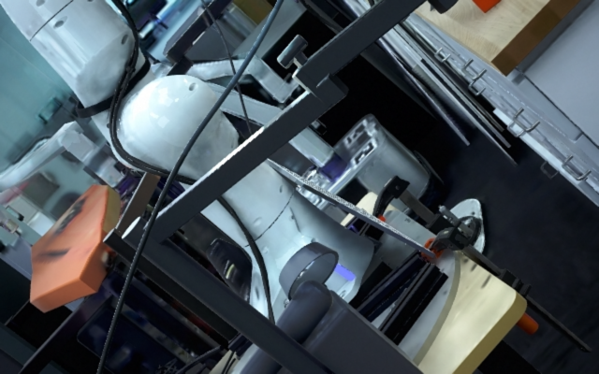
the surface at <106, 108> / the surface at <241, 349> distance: 0.53 metres.
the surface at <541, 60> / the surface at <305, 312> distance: 0.58 metres.
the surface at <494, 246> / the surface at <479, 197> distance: 0.36 metres.
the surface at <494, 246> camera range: 3.02 metres.
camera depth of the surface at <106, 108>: 1.31 metres.
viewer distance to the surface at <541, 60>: 1.42 metres.
